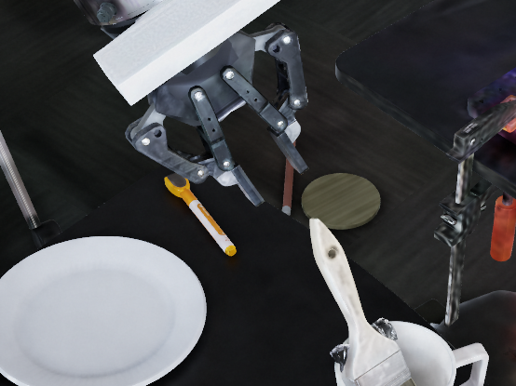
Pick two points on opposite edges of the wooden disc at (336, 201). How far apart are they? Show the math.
Physical size ~ 12.2 cm
Endpoints: (301, 201), (379, 201)
Apparent size = 379 - 301 = 78 px
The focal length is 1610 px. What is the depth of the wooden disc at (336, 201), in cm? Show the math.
Distance from the camera = focal length * physical size / apparent size = 1610 * 12.2 / 78 = 251.8 cm
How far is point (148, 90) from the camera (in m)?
1.00
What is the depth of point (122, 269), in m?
1.44
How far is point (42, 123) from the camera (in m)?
2.65
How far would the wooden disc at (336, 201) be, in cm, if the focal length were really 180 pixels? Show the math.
Distance from the camera = focal length * physical size / apparent size = 180 * 12.2 / 78 = 28.2 cm
